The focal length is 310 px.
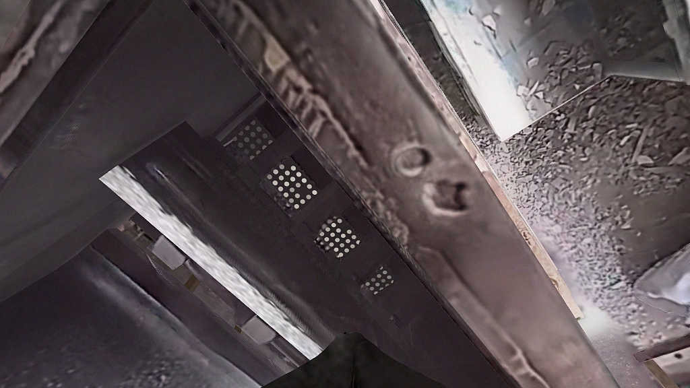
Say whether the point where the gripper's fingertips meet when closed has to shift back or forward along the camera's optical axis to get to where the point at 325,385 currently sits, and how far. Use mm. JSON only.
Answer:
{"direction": "back", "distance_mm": 52}

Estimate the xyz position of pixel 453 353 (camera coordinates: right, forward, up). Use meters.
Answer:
(0.211, 0.601, -0.312)

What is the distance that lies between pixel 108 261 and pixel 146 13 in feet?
1.91

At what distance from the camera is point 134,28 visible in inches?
5.00

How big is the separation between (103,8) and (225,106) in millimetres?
325

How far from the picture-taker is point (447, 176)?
134mm

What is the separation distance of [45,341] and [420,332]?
0.66m

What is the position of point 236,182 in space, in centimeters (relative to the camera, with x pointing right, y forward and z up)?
(-11.7, 33.3, 1.2)

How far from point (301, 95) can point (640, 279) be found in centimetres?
199.8

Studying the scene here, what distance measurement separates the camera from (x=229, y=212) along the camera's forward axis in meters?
0.32

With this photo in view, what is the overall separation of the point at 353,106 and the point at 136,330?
636mm

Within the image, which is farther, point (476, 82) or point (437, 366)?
point (476, 82)

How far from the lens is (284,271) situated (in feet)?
1.13

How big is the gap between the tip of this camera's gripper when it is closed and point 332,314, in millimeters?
281

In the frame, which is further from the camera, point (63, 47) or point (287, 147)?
point (287, 147)

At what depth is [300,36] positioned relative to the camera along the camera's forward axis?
11.6 cm

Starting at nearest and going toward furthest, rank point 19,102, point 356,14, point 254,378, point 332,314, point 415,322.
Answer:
1. point 356,14
2. point 19,102
3. point 332,314
4. point 254,378
5. point 415,322

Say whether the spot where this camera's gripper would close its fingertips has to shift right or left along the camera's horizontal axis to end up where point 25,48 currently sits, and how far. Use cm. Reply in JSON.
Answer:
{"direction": "left", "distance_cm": 13.3}

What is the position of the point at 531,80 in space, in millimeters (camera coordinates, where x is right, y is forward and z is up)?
(559, 923, 341)

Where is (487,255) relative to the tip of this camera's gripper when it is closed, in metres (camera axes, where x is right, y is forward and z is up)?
(0.067, 0.046, 0.022)

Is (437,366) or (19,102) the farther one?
(437,366)

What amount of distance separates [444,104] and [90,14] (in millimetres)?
340

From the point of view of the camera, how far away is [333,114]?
0.13 m

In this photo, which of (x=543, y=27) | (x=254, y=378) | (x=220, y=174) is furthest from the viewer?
(x=543, y=27)

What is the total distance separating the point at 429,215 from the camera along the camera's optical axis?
0.465ft

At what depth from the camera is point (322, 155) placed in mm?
129

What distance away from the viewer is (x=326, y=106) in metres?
0.13
